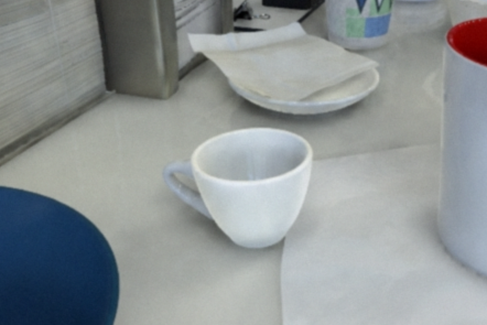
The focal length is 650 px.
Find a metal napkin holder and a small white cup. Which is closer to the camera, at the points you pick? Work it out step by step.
Metal napkin holder: at (136, 54), depth ~ 51.5 cm
Small white cup: at (225, 170), depth ~ 36.3 cm
Compare the depths: 36.3 < 51.5
Answer: small white cup
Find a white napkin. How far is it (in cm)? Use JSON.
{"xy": [290, 66], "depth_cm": 54.9}
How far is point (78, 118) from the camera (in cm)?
49.5
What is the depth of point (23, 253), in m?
0.27
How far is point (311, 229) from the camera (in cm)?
36.1
